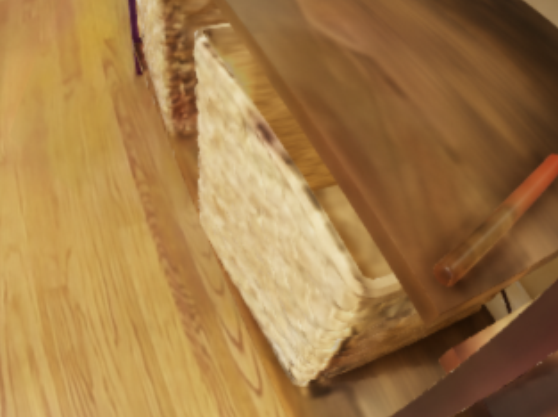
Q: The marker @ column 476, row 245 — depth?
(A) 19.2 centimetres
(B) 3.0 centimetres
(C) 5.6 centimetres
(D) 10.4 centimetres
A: A
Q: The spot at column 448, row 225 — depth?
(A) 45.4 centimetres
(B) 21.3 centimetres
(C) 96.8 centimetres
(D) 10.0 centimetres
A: B
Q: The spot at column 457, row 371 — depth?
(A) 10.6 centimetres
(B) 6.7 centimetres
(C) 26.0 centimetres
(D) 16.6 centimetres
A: D
